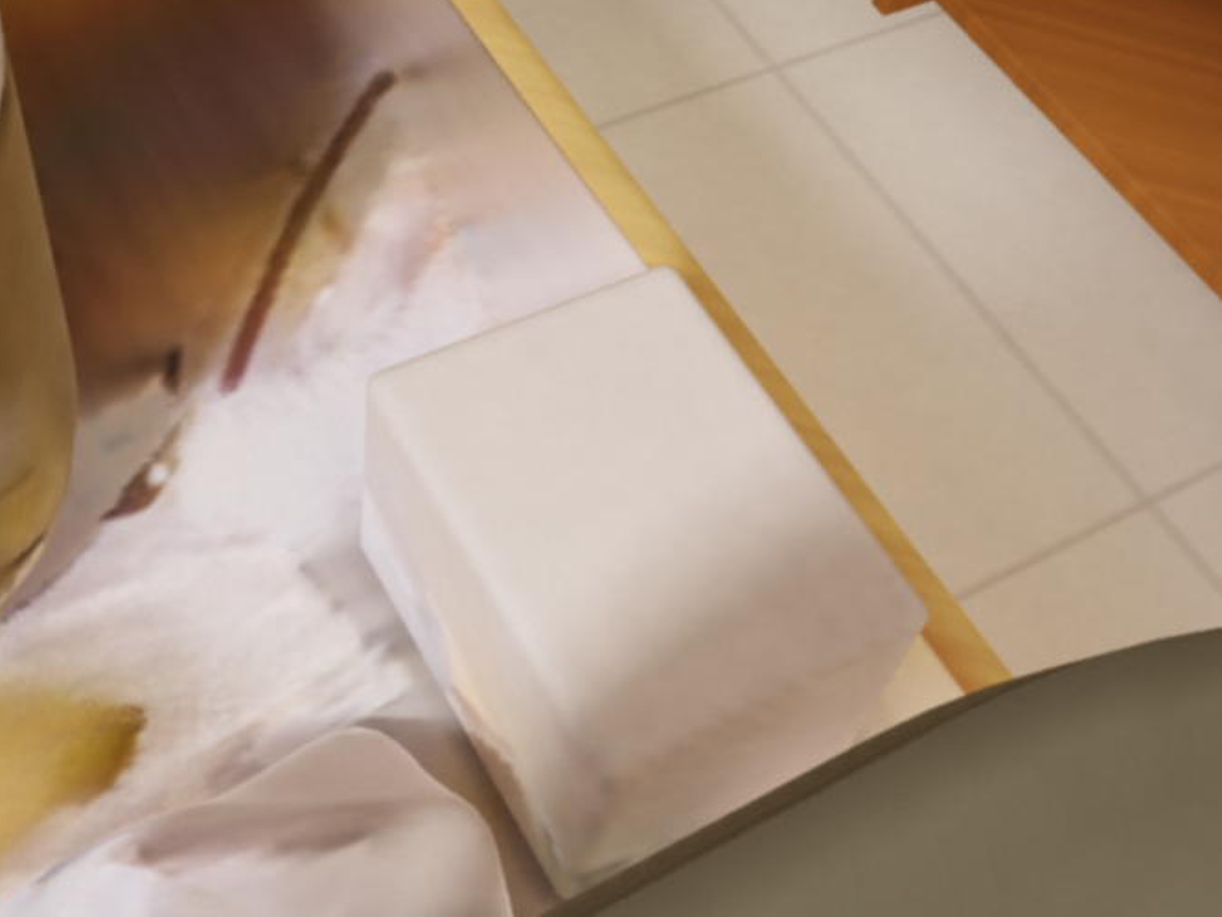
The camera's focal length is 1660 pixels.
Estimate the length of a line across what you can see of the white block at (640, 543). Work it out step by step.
Real size ≈ 12.7 cm
Endpoints: (428, 664), (809, 449)
Apparent size = √((809 - 428)² + (664 - 449)²) = 437 px
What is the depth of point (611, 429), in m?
0.447
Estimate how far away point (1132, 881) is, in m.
0.168
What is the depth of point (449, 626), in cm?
46.1
